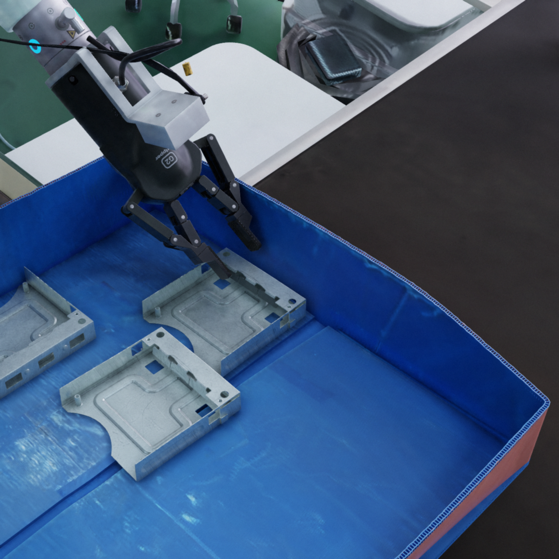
- distance camera to pixel <5, 452> (cm): 79.6
- farther from viewpoint pixel <351, 16> vs pixel <174, 108>: pixel <351, 16>
- the silver metal accessory at <158, 415> depth from viewpoint (cm): 82.3
- spatial distance pixel <364, 303> to the silver metal accessory at <158, 415> (cm): 21.7
